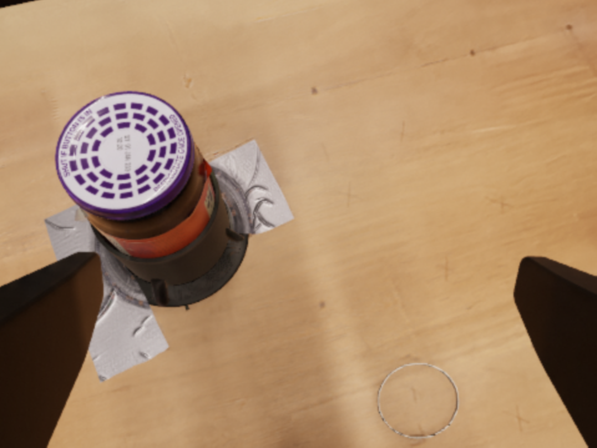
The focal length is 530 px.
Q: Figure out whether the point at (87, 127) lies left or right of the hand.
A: Pretty sure it's left.
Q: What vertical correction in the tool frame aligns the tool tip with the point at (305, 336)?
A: The gripper should go 16.1cm down.
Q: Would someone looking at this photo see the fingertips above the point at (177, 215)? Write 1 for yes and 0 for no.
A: 0.
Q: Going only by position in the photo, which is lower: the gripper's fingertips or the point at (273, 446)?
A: In the photo, the point at (273, 446) appears lower than the gripper's fingertips.
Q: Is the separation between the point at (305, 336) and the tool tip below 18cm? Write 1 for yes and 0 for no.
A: 0
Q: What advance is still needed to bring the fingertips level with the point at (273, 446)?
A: 15.6cm along the approach axis.
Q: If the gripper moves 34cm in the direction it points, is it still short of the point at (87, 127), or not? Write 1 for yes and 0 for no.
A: 0
